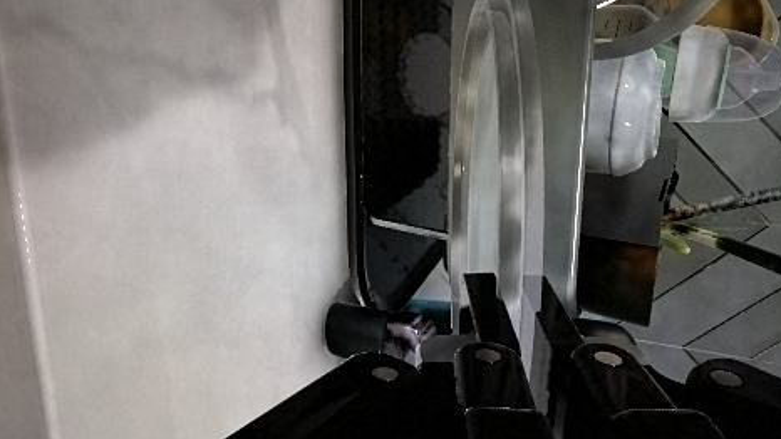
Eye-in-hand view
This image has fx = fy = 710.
The camera is separated from the long thin tube at <780, 191> by 38.7 cm.
The forward offset of the black utensil at <778, 260> from the gripper's fingertips along the gripper's pointing direction is 17.8 cm.
The horizontal offset in the image from the tool tip to the black utensil at <778, 260> is 17.2 cm right.
The lateral move that lines the hand up with the long thin tube at <780, 191> is 19.0 cm right.
